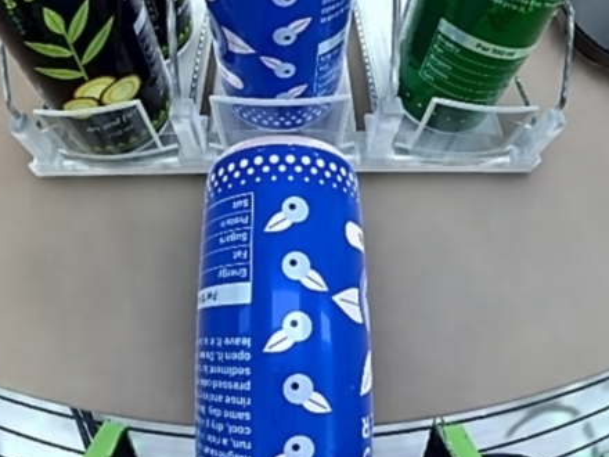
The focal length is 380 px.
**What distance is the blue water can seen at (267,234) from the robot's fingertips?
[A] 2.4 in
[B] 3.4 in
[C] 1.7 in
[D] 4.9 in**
A

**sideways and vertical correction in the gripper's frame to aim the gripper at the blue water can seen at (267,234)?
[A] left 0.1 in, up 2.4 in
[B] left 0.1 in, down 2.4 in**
A

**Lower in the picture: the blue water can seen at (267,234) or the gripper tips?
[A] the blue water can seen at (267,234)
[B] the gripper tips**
B

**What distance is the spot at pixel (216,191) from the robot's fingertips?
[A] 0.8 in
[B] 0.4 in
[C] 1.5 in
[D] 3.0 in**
D

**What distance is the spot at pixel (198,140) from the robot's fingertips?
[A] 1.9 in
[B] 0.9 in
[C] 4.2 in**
C

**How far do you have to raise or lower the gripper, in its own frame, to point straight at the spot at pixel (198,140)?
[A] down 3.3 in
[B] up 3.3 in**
B

